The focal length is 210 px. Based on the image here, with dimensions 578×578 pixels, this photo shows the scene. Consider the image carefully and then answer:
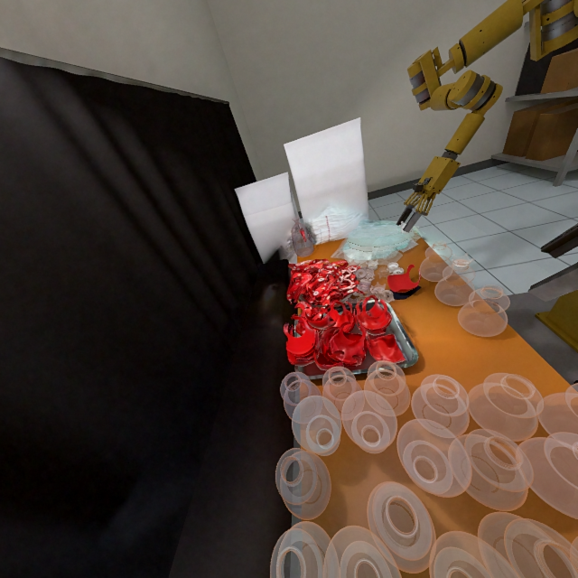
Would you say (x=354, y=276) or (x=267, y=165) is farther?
(x=267, y=165)

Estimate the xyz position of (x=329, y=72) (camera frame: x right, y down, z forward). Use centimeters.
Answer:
(32.8, -176.7, 171.5)

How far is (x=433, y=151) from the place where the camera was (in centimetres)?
200.8

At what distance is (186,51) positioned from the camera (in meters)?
1.07

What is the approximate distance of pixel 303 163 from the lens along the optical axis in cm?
103.6

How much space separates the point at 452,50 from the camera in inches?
26.57

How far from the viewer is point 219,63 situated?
1526mm

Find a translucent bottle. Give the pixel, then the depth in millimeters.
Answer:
(304, 247), 1112 millimeters

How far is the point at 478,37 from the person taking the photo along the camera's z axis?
63.4cm

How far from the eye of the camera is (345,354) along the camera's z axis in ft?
1.98

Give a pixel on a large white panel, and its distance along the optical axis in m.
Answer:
(328,181), 1.033 m

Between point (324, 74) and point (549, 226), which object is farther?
point (324, 74)

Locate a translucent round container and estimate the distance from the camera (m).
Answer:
(435,456), 0.319 m

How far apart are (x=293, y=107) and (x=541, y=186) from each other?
2047mm

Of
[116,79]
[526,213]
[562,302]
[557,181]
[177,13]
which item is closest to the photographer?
[116,79]

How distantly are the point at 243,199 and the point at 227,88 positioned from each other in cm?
110.3

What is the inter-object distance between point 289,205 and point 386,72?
1621 millimetres

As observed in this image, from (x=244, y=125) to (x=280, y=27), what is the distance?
0.68 meters

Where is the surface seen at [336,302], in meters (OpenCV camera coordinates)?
(0.160, 0.047, 0.710)

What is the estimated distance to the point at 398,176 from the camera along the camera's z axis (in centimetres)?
215.7
